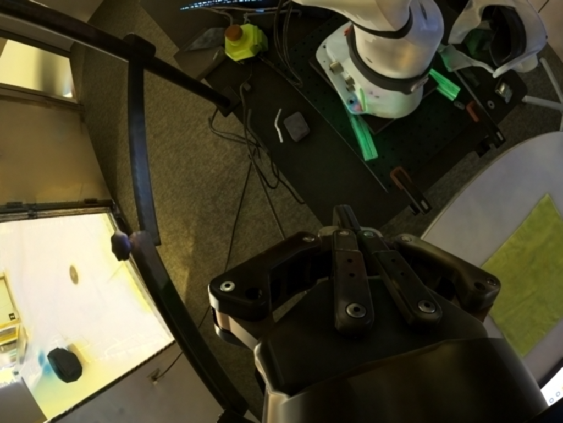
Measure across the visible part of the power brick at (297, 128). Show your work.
True size ~ 5.2 cm
Edge pixels: (290, 115), (302, 137)
Size in pixels = sqrt((302 - 290)**2 + (137 - 115)**2) = 25 px
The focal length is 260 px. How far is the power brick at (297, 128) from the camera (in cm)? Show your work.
Distance from the camera = focal length * true size / size in pixels = 260 * 5.2 / 25 = 54.1 cm
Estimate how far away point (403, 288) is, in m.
0.077
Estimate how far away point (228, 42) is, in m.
0.490
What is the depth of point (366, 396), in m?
0.033
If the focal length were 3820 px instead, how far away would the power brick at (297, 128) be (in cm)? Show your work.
Distance from the camera = focal length * true size / size in pixels = 3820 * 5.2 / 25 = 794.6 cm
